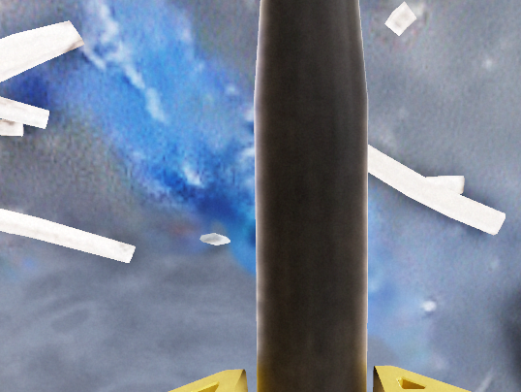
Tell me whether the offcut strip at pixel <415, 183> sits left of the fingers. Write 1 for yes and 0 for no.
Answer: 0
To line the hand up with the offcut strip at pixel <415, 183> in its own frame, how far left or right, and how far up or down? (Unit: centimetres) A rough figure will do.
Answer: It's 4 cm right and 3 cm up.
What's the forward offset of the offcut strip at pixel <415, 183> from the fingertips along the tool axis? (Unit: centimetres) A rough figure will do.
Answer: Around 7 cm forward.
